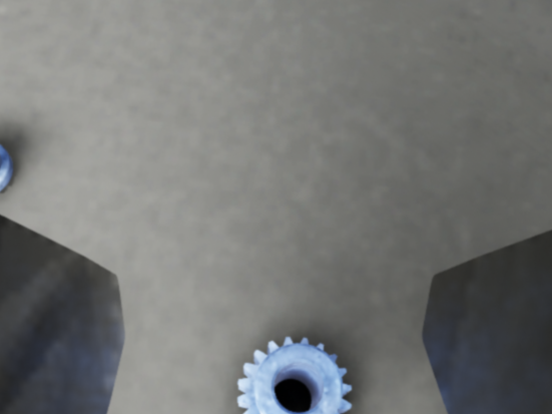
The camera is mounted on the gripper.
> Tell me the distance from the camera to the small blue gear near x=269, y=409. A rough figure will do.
11 cm
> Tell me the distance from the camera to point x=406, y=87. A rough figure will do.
17 cm
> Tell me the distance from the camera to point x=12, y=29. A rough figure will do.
17 cm
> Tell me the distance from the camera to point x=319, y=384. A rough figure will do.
12 cm
